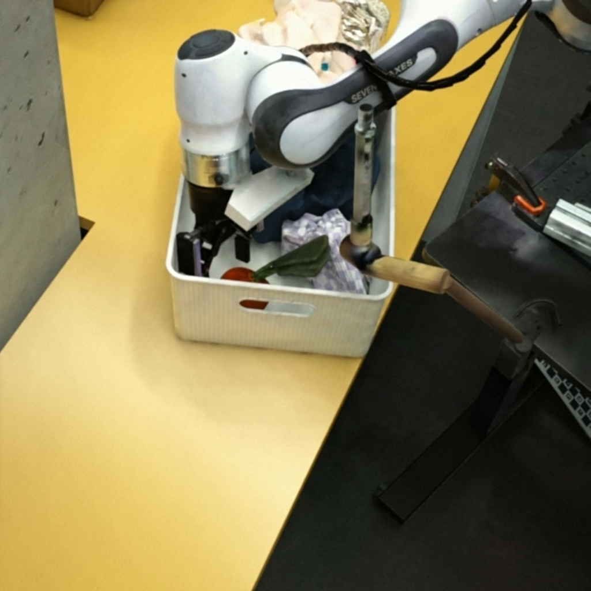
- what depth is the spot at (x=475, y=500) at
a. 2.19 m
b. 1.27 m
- a. 2.19 m
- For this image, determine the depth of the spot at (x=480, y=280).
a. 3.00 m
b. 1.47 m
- b. 1.47 m
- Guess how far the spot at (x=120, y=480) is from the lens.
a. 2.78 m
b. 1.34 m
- b. 1.34 m
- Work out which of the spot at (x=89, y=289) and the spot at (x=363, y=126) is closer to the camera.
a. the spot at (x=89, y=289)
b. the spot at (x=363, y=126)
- b. the spot at (x=363, y=126)
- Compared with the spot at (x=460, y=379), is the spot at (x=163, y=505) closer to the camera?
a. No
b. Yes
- b. Yes
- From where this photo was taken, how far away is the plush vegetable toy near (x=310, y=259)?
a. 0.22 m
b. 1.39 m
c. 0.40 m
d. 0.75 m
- b. 1.39 m
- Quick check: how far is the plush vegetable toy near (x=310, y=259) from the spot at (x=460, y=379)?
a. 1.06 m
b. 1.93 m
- a. 1.06 m
